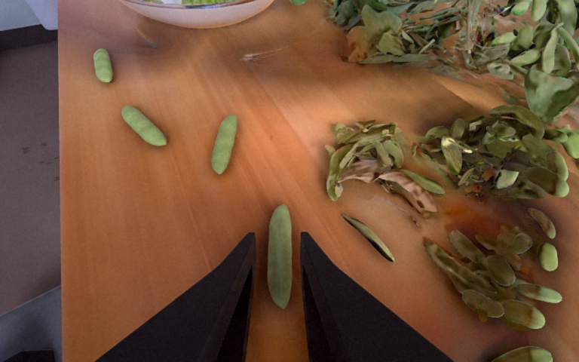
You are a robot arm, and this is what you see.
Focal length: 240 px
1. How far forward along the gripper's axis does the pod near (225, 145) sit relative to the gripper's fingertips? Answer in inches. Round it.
It's 3 inches.
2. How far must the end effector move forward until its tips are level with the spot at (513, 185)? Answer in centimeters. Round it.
Around 5 centimeters forward.
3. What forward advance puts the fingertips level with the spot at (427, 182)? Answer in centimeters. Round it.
4 centimeters from the fingertips.
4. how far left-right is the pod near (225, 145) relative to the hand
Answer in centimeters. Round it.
That's 4 centimeters to the left.
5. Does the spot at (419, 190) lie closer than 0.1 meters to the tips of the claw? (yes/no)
yes
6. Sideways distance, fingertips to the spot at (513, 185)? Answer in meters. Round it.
Close to 0.15 meters to the right.
